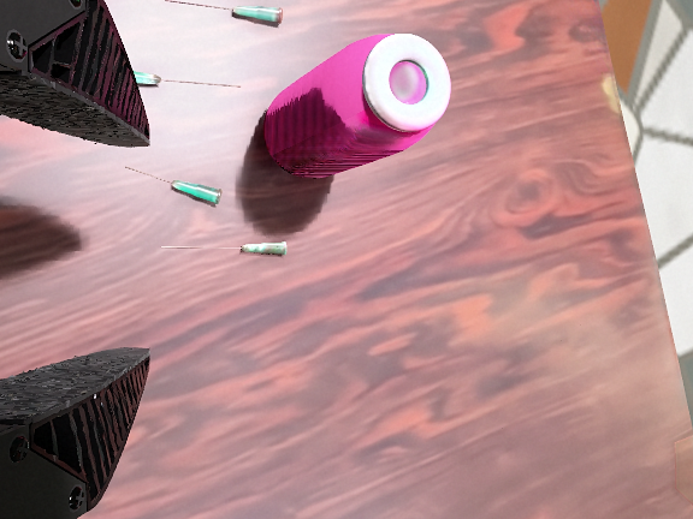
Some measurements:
What is the Euclidean distance between the spot at <146, 48> and the pink thread spool seen at <343, 126>?
(A) 11 centimetres
(B) 20 centimetres
A
distance from camera to the spot at <406, 267>?
(A) 20 centimetres
(B) 87 centimetres
(C) 33 centimetres
(D) 53 centimetres
C
Tell which is farther away: the green needle seen at <201, 189> or the pink thread spool seen at <343, 126>.
(A) the pink thread spool
(B) the green needle
B
Which is farther out, the spot at <409, 149> or the spot at <146, 48>?
(A) the spot at <146, 48>
(B) the spot at <409, 149>
B
Compared with the spot at <549, 406>, is the spot at <164, 224> farther from the camera?
(A) Yes
(B) No
B
